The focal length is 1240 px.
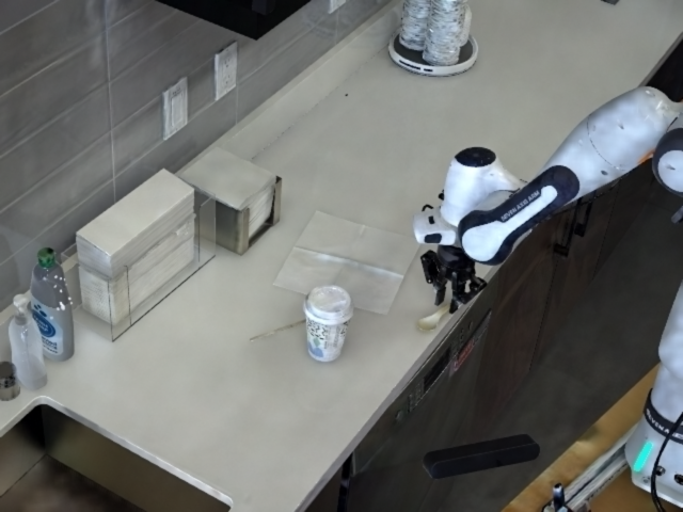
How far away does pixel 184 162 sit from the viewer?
2.488 meters

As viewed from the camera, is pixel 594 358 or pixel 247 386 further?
pixel 594 358

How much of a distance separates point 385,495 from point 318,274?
0.461m

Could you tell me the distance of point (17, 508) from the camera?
2.158 metres

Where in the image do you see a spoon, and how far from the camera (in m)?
[431,322], 2.347 m

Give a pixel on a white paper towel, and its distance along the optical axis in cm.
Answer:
[321,261], 245.7 cm

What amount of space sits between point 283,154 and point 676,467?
3.569 ft

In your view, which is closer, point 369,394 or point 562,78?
point 369,394

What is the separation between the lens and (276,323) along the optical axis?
2316 mm

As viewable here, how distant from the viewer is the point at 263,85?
2.654m

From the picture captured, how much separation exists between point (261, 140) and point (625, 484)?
1062mm

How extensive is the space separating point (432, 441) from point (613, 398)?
0.983m

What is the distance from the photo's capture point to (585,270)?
137.66 inches

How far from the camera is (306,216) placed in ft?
8.417

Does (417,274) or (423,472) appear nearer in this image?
(417,274)

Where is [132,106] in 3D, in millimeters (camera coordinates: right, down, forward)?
(-377, -271, 2242)

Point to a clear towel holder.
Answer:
(90,287)

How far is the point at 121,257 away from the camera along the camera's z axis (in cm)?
219.0

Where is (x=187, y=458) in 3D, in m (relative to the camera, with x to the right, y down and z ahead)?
(-0.256, 0.335, 2.056)

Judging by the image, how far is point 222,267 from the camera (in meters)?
2.424
